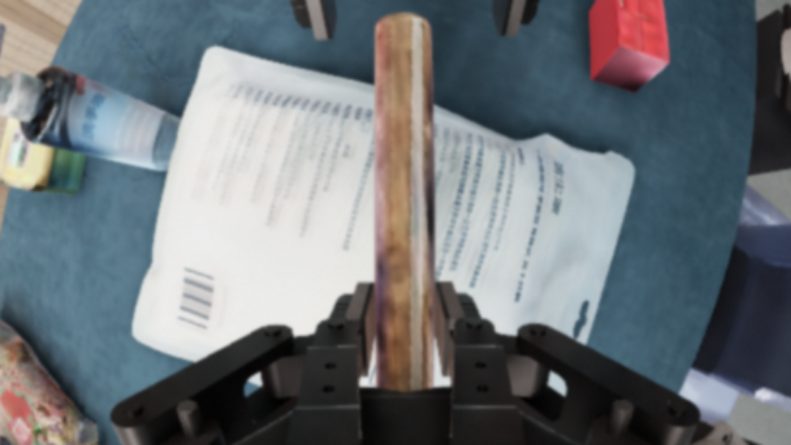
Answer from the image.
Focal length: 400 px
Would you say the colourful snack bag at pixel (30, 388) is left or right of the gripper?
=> left
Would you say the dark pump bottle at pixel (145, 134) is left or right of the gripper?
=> left
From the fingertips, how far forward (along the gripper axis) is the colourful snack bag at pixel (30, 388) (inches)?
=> 2.2 in
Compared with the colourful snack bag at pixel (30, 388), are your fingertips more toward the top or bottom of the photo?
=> top
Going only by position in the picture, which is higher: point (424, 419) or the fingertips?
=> the fingertips
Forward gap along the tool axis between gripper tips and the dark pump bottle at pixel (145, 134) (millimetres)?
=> 88 mm
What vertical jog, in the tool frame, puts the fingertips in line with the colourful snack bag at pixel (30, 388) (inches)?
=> down: 5.5 in
